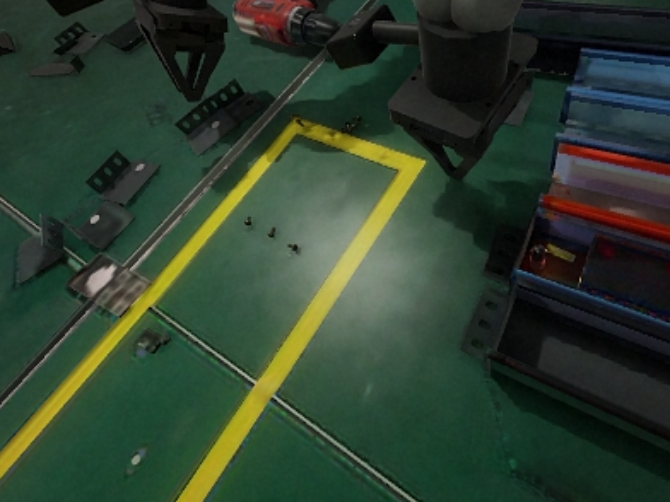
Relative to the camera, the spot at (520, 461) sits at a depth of 23.8 cm.
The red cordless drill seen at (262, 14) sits 54.2 cm from the camera.
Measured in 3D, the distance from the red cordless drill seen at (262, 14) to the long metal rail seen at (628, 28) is 45.6 cm.
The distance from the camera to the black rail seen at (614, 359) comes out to 23.5 cm.
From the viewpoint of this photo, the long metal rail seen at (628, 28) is 33.7 cm away.
